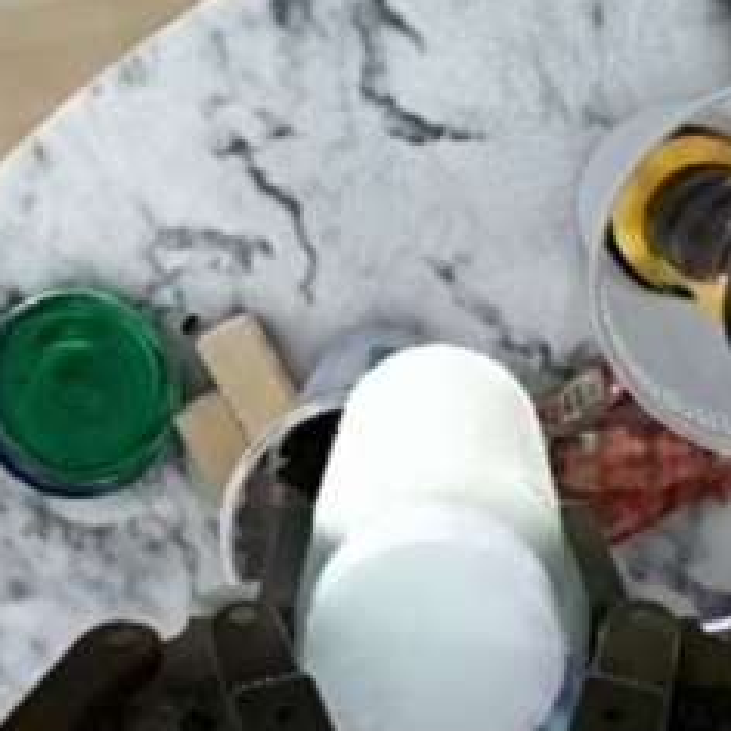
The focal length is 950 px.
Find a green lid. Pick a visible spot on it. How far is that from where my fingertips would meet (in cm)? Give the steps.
Where the fingertips would meet: pixel (437, 542), depth ≈ 20.6 cm
Green lid: pixel (41, 379), depth ≈ 42.1 cm
Forward = object depth - fingertip depth = 42.1 - 20.6 = 21.5 cm
Right of the fingertips ≈ -17.1 cm
Down from the fingertips ≈ -0.2 cm
Straight-line distance = √(forward² + right² + down²) = √(21.5² + (-17.1)² + (-0.2)²) = 27.5 cm
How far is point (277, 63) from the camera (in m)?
0.40
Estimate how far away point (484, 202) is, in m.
0.41
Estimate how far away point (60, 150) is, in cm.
41.0
